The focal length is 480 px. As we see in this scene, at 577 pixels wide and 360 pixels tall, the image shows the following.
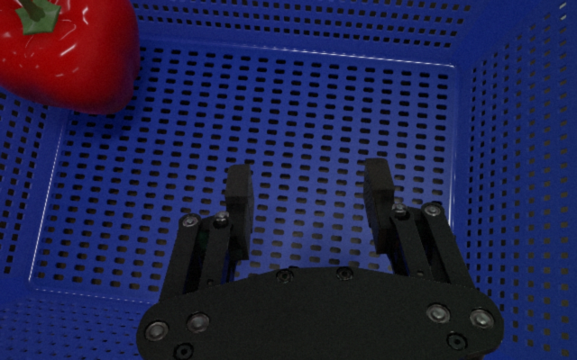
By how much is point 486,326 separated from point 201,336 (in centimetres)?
6.9

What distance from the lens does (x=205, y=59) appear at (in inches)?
12.99

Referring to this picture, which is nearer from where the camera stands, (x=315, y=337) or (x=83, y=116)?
(x=315, y=337)

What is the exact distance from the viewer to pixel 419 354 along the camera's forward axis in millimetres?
110

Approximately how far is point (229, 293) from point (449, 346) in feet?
0.183

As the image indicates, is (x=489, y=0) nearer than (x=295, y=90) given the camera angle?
Yes

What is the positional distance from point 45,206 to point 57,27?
0.124 m

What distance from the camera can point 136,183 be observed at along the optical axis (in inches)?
12.66

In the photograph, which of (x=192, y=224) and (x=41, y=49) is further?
(x=41, y=49)

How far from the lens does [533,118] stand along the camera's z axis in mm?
245

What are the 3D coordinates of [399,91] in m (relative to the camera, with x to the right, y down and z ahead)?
(0.075, -0.060, 0.321)

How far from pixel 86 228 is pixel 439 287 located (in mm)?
250

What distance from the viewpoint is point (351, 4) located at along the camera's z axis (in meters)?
0.290

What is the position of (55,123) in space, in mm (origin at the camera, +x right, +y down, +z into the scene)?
(-155, -38, 318)

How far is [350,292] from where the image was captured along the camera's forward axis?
124 millimetres

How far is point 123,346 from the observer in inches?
9.17

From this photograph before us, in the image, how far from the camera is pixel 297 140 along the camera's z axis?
316 millimetres
